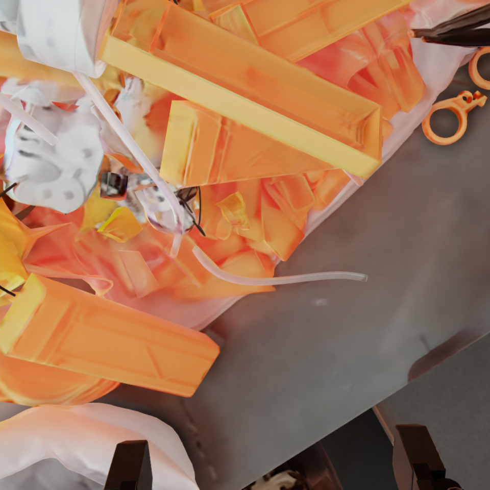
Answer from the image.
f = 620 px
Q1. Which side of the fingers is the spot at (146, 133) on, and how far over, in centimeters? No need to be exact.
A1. Roughly 5 cm to the left for the spot at (146, 133).

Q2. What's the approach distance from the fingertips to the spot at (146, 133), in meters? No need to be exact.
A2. Approximately 0.15 m.

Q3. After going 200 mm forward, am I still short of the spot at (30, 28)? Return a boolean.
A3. False

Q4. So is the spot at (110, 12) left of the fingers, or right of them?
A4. My answer: left.

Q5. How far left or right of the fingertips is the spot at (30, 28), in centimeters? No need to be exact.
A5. 8 cm to the left to line up with the spot at (30, 28).

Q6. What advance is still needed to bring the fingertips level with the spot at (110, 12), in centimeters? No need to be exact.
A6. 10 cm forward.

